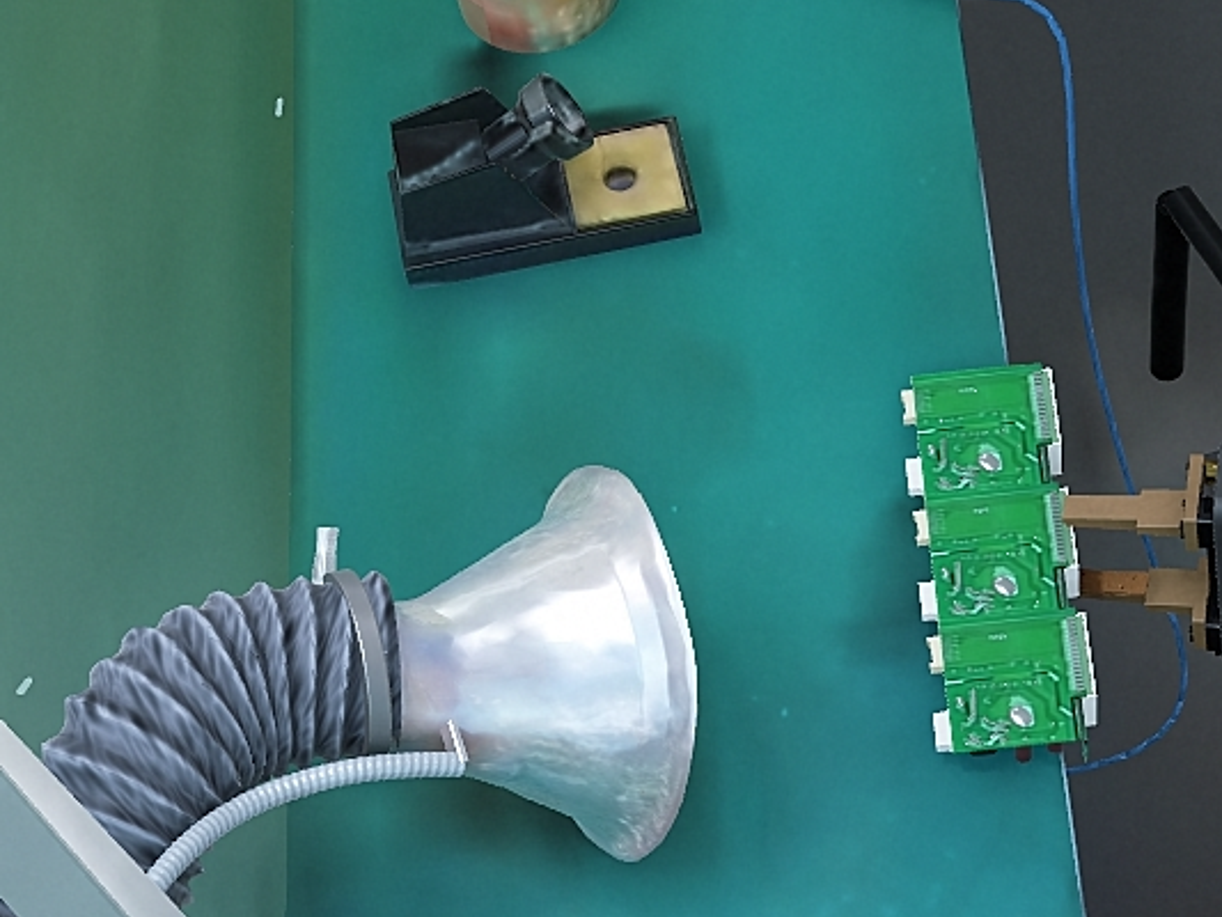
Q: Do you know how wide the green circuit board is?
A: 0.2 ft.
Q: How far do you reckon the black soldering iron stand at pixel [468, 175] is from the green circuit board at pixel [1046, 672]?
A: 1.3 ft.
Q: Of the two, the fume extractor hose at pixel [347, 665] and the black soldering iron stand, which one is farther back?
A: The black soldering iron stand.
